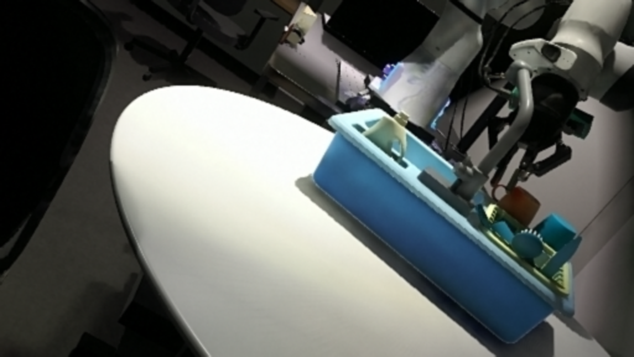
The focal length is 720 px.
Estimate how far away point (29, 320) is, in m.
2.026
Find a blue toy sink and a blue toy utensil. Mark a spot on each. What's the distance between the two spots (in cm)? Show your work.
Blue toy sink: pixel (436, 190), depth ≈ 92.4 cm
Blue toy utensil: pixel (525, 247), depth ≈ 89.5 cm
Gap across the image ≈ 12.8 cm
Depth gap = 92.4 - 89.5 = 2.9 cm
Total distance = sqrt(gap across the image^2 + depth gap^2) = sqrt(12.8^2 + 2.9^2) = 13.1 cm
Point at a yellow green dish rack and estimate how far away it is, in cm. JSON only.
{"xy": [523, 263], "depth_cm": 89.1}
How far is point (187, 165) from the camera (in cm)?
78.3
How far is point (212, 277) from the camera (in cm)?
62.4
